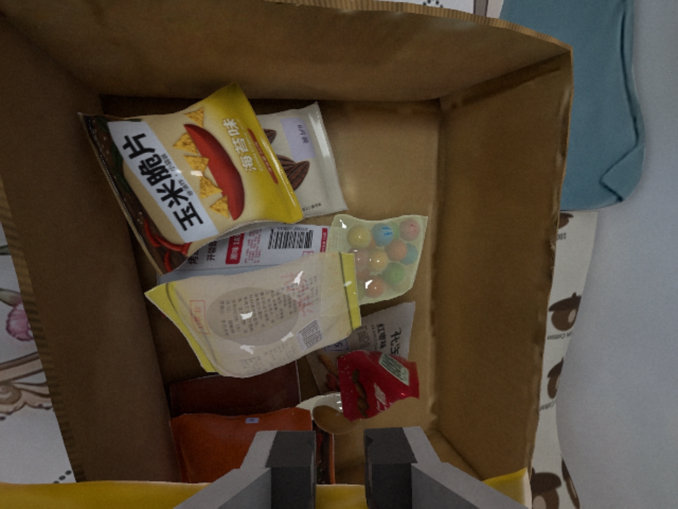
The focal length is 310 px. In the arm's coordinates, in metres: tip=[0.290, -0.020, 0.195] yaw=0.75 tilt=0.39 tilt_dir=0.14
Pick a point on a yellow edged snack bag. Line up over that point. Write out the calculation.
Yellow edged snack bag: pixel (287, 310)
Where the gripper would land: (274, 308)
Offset right in the picture ≈ 0.008 m
Offset up in the picture ≈ -0.003 m
Picture right, in the arm's axes = (cos(yaw), sin(yaw)) = (cos(0.75), sin(0.75)) = (0.732, 0.682)
Picture up, in the arm's axes = (-sin(yaw), cos(yaw)) = (-0.682, 0.732)
Move = offset right × picture right + offset up × picture up = 0.008 × (0.732, 0.682) + (-0.003) × (-0.682, 0.732) = (0.008, 0.003) m
Goal = tip + move = (0.290, -0.020) + (0.008, 0.003) = (0.298, -0.017) m
Distance to move = √(0.008² + 0.003²) = 0.009 m
Lined up to begin with (within 0.02 m)? 0.009 < 0.02, so yes
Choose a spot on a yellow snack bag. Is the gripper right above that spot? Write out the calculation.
Yellow snack bag: pixel (152, 177)
Where the gripper would land: (274, 308)
Offset right in the picture ≈ -0.055 m
Offset up in the picture ≈ 0.077 m
Picture right, in the arm's axes = (cos(yaw), sin(yaw)) = (cos(0.75), sin(0.75)) = (0.732, 0.682)
Picture up, in the arm's axes = (-sin(yaw), cos(yaw)) = (-0.682, 0.732)
Move = offset right × picture right + offset up × picture up = -0.055 × (0.732, 0.682) + 0.077 × (-0.682, 0.732) = (-0.093, 0.019) m
Goal = tip + move = (0.290, -0.020) + (-0.093, 0.019) = (0.197, -0.001) m
Distance to move = √((-0.093)² + 0.019²) = 0.095 m
Lined up (within 0.02 m)? 0.095 ≥ 0.02, so no
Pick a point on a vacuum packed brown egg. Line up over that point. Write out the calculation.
Vacuum packed brown egg: pixel (319, 405)
Where the gripper would land: (274, 308)
Offset right in the picture ≈ 0.036 m
Offset up in the picture ≈ -0.101 m
Picture right, in the arm's axes = (cos(yaw), sin(yaw)) = (cos(0.75), sin(0.75)) = (0.732, 0.682)
Picture up, in the arm's axes = (-sin(yaw), cos(yaw)) = (-0.682, 0.732)
Move = offset right × picture right + offset up × picture up = 0.036 × (0.732, 0.682) + (-0.101) × (-0.682, 0.732) = (0.095, -0.049) m
Goal = tip + move = (0.290, -0.020) + (0.095, -0.049) = (0.385, -0.069) m
Distance to move = √(0.095² + (-0.049)²) = 0.107 m
Lined up to begin with (within 0.02 m)? 0.107 ≥ 0.02, so no
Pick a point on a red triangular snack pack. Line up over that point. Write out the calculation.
Red triangular snack pack: pixel (377, 371)
Where the gripper would land: (274, 308)
Offset right in the picture ≈ 0.071 m
Offset up in the picture ≈ -0.058 m
Picture right, in the arm's axes = (cos(yaw), sin(yaw)) = (cos(0.75), sin(0.75)) = (0.732, 0.682)
Picture up, in the arm's axes = (-sin(yaw), cos(yaw)) = (-0.682, 0.732)
Move = offset right × picture right + offset up × picture up = 0.071 × (0.732, 0.682) + (-0.058) × (-0.682, 0.732) = (0.092, 0.006) m
Goal = tip + move = (0.290, -0.020) + (0.092, 0.006) = (0.382, -0.014) m
Distance to move = √(0.092² + 0.006²) = 0.092 m
Lined up to begin with (within 0.02 m)? 0.092 ≥ 0.02, so no
